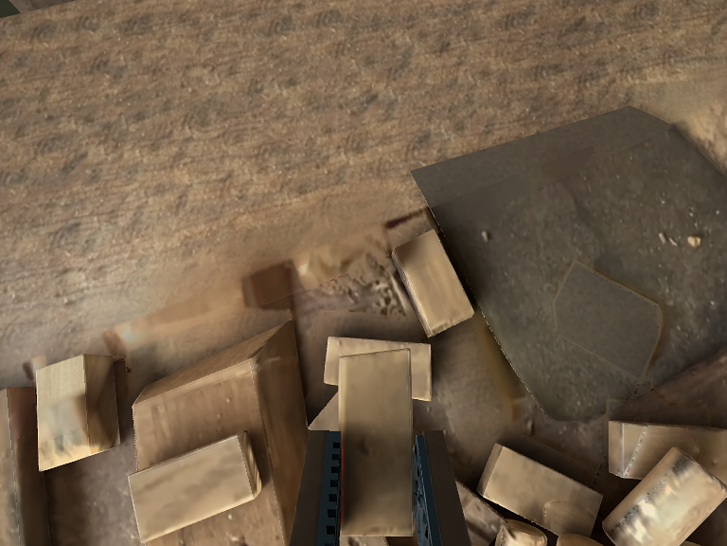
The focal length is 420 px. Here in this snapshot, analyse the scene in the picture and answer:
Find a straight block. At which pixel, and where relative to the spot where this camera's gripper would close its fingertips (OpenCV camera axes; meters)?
[390,471], offset (0.004, 0.002, -0.003)

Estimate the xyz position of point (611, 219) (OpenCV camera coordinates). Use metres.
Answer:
(0.128, -0.028, 0.220)

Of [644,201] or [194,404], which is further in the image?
[644,201]

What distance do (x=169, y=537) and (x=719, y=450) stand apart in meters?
0.234

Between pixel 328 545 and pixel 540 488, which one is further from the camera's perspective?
pixel 540 488

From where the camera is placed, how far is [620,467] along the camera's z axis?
184 millimetres

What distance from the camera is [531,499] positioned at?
0.590 feet

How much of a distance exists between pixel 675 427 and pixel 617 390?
0.025 m

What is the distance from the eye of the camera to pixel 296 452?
0.610 ft

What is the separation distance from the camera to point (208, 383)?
182mm

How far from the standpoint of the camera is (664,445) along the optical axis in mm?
186

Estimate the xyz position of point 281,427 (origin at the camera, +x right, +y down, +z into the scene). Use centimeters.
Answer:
(-3.5, 6.7, 18.4)

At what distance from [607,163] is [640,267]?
5.8 centimetres

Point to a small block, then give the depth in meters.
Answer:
(90, 381), 0.180 meters

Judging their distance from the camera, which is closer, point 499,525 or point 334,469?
point 334,469

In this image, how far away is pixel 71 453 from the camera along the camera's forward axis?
0.171 meters

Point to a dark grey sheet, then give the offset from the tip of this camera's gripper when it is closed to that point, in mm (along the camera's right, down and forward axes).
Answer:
[612,229], offset (125, -79, 90)

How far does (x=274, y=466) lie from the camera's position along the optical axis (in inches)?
6.91

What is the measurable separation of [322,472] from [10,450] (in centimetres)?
15.2

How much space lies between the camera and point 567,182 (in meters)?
0.225
